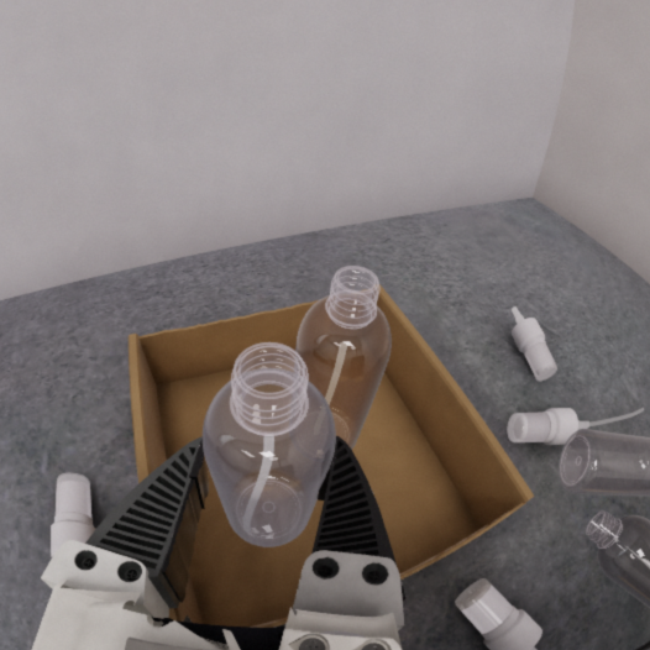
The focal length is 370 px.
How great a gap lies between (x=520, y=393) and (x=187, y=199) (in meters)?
0.296

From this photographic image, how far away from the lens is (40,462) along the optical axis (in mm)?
156

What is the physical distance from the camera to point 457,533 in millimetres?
163

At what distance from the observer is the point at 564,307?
1.015 ft

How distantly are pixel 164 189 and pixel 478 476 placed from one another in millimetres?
289

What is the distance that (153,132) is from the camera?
22.3cm

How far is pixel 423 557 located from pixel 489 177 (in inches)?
17.48

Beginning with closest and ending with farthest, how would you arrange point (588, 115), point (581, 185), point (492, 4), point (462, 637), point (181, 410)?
point (462, 637) < point (181, 410) < point (492, 4) < point (588, 115) < point (581, 185)

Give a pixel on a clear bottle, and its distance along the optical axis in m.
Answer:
(287, 460), 0.082 m

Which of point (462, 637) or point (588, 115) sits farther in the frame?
point (588, 115)

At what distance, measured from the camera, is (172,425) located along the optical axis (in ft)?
0.624

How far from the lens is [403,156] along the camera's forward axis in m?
0.345

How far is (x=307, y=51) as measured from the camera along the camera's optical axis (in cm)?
23.1

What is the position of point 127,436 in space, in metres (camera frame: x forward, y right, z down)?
(0.182, -0.109, 0.067)

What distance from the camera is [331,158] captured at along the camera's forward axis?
1.020 feet

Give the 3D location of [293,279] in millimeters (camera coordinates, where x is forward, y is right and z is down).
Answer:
(299, -26, -37)

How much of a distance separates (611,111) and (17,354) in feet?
2.298

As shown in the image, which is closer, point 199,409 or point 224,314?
point 199,409
